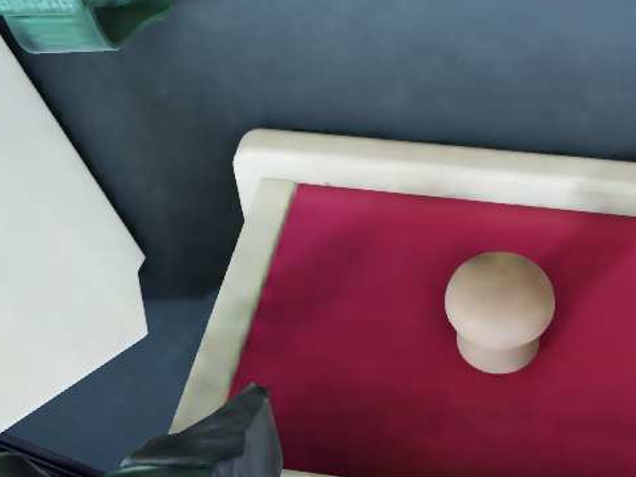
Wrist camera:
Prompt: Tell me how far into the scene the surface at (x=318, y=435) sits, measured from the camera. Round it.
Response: The camera is 0.25 m from the surface at (x=318, y=435).

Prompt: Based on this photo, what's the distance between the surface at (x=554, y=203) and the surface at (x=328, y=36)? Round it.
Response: It comes to 0.07 m.

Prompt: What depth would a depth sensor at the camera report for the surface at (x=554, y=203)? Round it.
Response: Roughly 0.29 m from the viewpoint.

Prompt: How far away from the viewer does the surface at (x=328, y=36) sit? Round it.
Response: It's 0.28 m away.

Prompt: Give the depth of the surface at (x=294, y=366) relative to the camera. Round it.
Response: 0.26 m from the camera.

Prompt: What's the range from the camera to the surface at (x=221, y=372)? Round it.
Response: The depth is 0.26 m.

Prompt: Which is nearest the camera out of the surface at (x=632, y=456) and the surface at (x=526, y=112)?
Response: That would be the surface at (x=632, y=456).

